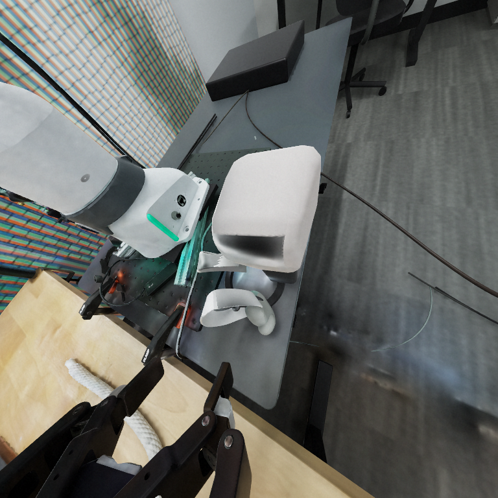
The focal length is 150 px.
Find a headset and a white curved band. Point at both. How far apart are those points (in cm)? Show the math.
Headset: at (268, 184), depth: about 7.9 cm
White curved band: at (246, 299), depth: about 17.2 cm
Offset in the image plane: about 9.5 cm
Depth offset = 17.2 - 7.9 = 9.3 cm
Distance = sqrt(offset in the image plane^2 + depth offset^2) = sqrt(9.5^2 + 9.3^2) = 13.3 cm
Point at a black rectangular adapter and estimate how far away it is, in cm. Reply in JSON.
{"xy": [154, 283], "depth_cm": 31.1}
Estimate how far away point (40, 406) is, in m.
0.315
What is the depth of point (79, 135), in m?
0.180
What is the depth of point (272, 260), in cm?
9.5
